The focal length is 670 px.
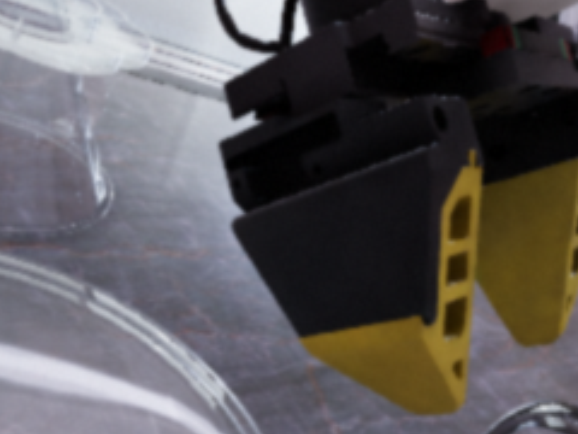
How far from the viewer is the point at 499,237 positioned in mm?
229

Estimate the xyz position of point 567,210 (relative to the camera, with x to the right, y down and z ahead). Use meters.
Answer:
(0.089, -0.002, 0.214)

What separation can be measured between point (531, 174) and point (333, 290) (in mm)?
101

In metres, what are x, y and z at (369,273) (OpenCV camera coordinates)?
(0.018, 0.013, 0.148)

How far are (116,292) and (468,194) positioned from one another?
16.6cm

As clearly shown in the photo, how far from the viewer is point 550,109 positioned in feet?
0.709

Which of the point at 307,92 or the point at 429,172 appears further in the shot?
the point at 307,92

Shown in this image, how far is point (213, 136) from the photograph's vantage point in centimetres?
45.6

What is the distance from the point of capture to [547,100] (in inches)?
8.38

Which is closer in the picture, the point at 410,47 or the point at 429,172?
the point at 429,172

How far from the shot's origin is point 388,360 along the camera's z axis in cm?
15.3

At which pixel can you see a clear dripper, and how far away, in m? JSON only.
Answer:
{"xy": [1, 133], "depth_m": 0.268}

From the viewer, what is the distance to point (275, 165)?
0.178m

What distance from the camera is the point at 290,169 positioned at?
17.5 cm

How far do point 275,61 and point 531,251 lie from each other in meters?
0.110

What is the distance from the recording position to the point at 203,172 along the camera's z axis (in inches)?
15.79

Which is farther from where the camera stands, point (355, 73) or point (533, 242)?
point (533, 242)

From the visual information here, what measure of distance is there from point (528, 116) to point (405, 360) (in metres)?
0.109
